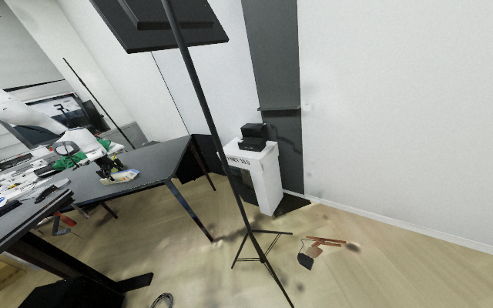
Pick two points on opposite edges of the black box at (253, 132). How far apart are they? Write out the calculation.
Actual size: about 22.3 cm
Endpoints: (241, 132), (267, 132)
Apparent size = 267 - 241 = 26 px
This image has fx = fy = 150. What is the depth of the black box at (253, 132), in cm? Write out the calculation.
Distance from the camera = focal length * actual size / apparent size = 150 * 22.3 / 26 = 128.7 cm
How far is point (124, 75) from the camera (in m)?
2.115
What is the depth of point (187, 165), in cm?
200.3
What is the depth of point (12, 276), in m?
1.391
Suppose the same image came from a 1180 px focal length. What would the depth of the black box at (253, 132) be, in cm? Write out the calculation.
Distance from the camera = focal length * actual size / apparent size = 1180 * 22.3 / 26 = 1012.1 cm
